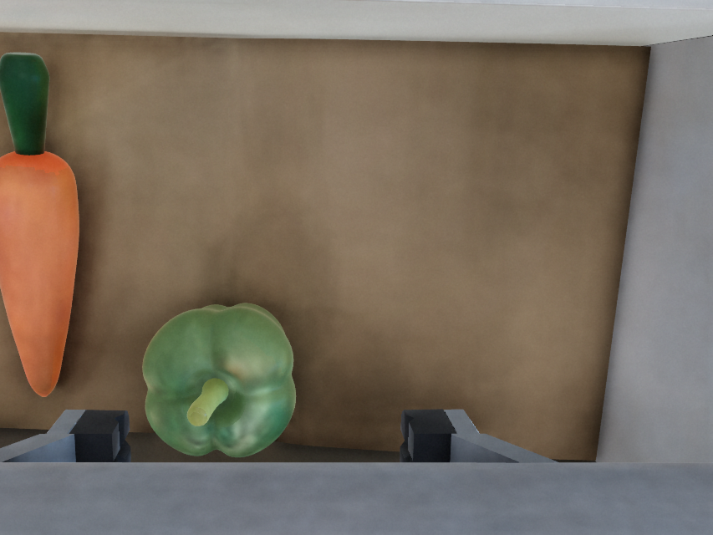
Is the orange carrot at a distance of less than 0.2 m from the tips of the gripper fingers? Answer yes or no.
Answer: Yes
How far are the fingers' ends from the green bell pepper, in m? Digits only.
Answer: 0.042
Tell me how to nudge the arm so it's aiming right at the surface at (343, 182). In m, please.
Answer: right by 0.025, up by 0.056
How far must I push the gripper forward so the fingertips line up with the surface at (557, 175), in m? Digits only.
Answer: 0.080
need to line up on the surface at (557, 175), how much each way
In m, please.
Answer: right by 0.097, up by 0.059
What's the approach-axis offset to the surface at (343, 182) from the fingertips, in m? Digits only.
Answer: 0.085
